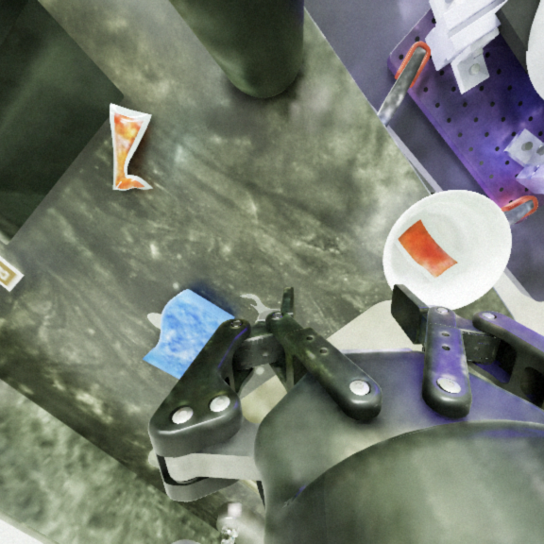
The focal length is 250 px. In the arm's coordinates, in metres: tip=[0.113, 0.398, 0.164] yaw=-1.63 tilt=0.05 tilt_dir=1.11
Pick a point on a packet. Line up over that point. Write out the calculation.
Packet: pixel (441, 257)
Going straight down, the gripper lands at: (328, 253)
Error right in the image ≈ 0.125 m
Error up in the image ≈ -0.005 m
Image right, in the arm's axes = (cos(yaw), sin(yaw)) = (cos(-1.63), sin(-1.63)) = (-0.059, -0.998)
Image up, in the arm's axes = (-sin(yaw), cos(yaw)) = (0.998, -0.059)
Move = error right × image right + error up × image up = 0.125 × (-0.059, -0.998) + (-0.005) × (0.998, -0.059) = (-0.012, -0.124) m
Target = tip + move = (0.113, 0.398) + (-0.012, -0.124) = (0.101, 0.274) m
Distance to move = √((-0.012)² + (-0.124)²) = 0.125 m
Lined up already (within 0.02 m)? 0.125 ≥ 0.02, so no
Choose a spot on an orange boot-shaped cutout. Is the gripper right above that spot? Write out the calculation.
Orange boot-shaped cutout: pixel (124, 148)
Going straight down, the gripper lands at: (328, 253)
Error right in the image ≈ -0.206 m
Error up in the image ≈ 0.114 m
Image right, in the arm's axes = (cos(yaw), sin(yaw)) = (cos(-1.63), sin(-1.63)) = (-0.059, -0.998)
Image up, in the arm's axes = (-sin(yaw), cos(yaw)) = (0.998, -0.059)
Move = error right × image right + error up × image up = -0.206 × (-0.059, -0.998) + 0.114 × (0.998, -0.059) = (0.126, 0.199) m
Target = tip + move = (0.113, 0.398) + (0.126, 0.199) = (0.239, 0.597) m
Distance to move = √(0.126² + 0.199²) = 0.236 m
Lined up (within 0.02 m)? 0.236 ≥ 0.02, so no
